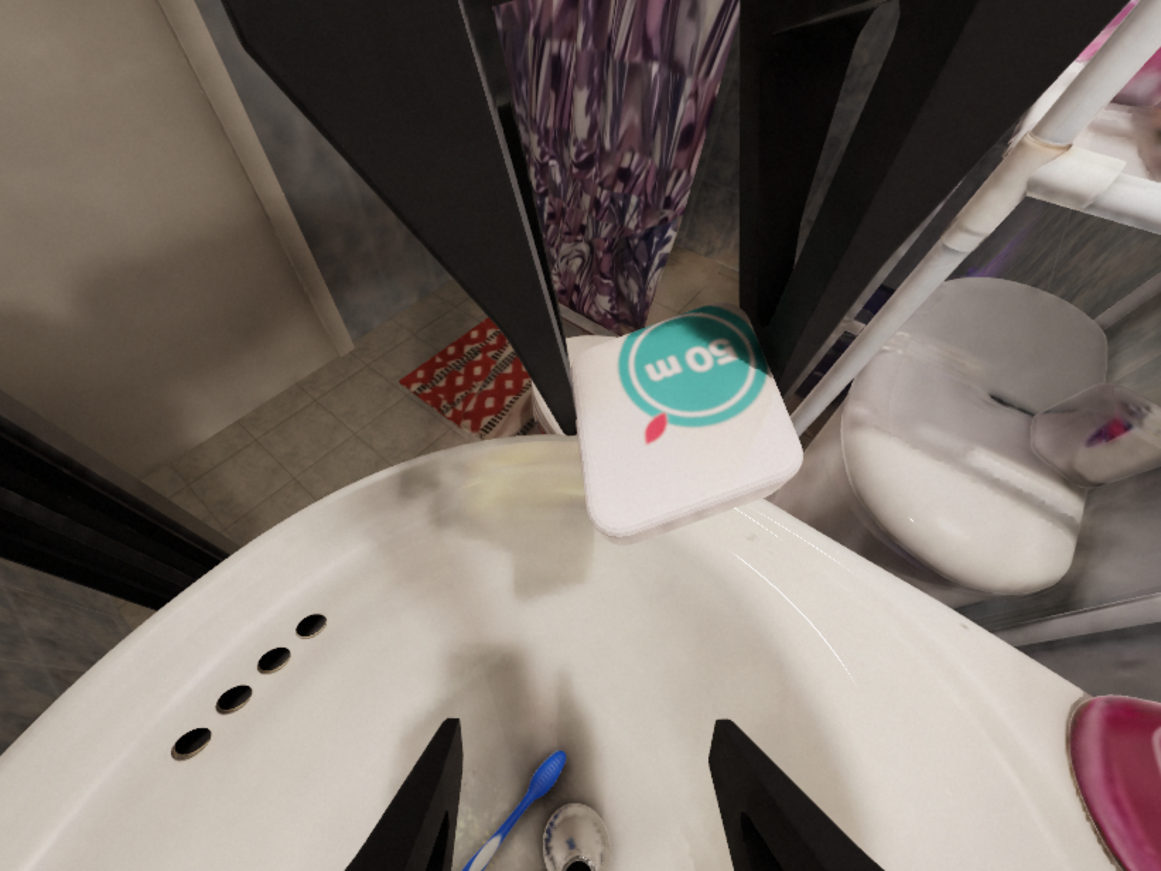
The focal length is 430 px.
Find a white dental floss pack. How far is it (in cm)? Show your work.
Location: (672, 407)
Edge pixels: (579, 458), (776, 386)
Size in the image = sqrt((776 - 579)^2 + (458 - 386)^2) = 210 px
Actual size ≈ 4.0 cm
Distance = focal length * actual size / size in the image = 430 * 4.0 / 210 = 8.2 cm
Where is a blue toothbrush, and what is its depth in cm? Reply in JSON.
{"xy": [549, 771], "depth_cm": 28.9}
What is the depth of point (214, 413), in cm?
125.2
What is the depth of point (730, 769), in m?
0.09
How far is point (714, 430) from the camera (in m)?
0.08
